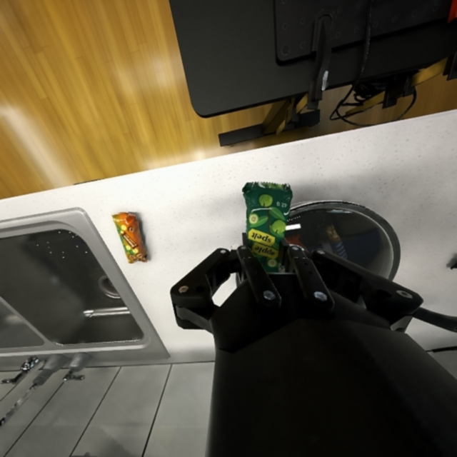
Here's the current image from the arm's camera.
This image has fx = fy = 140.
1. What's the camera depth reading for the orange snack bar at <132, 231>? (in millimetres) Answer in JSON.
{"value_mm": 277}
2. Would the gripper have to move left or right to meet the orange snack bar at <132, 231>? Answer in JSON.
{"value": "left"}
